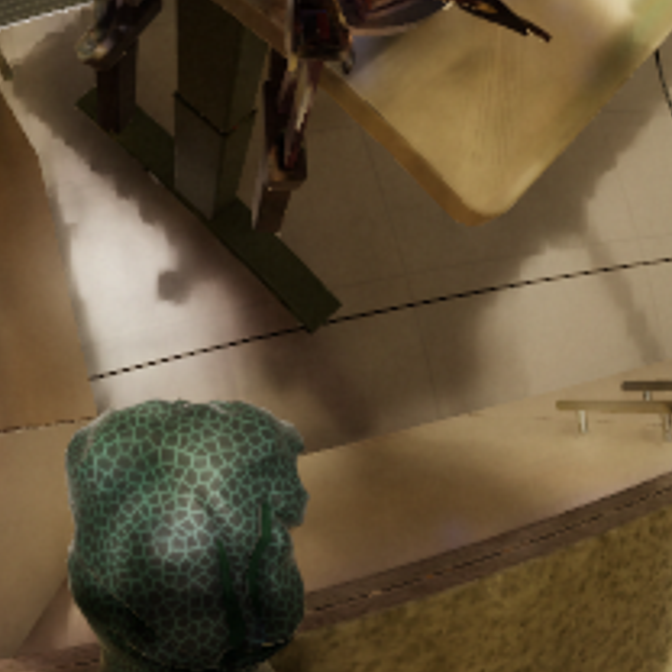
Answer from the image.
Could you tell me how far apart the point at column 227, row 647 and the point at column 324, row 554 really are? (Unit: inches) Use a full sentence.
The distance of the point at column 227, row 647 from the point at column 324, row 554 is about 10.6in.
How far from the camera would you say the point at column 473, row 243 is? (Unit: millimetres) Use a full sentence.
Seen from the camera, the point at column 473, row 243 lies at a depth of 1188mm.
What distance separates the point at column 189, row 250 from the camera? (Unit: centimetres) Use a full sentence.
The distance from the camera to the point at column 189, row 250 is 104.9cm.
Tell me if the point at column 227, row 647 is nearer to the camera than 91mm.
no
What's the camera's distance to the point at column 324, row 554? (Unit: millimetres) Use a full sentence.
From the viewpoint of this photo, the point at column 324, row 554 is 385mm away.
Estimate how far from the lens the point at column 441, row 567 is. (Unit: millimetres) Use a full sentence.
The z-distance from the camera to the point at column 441, row 567 is 229mm.
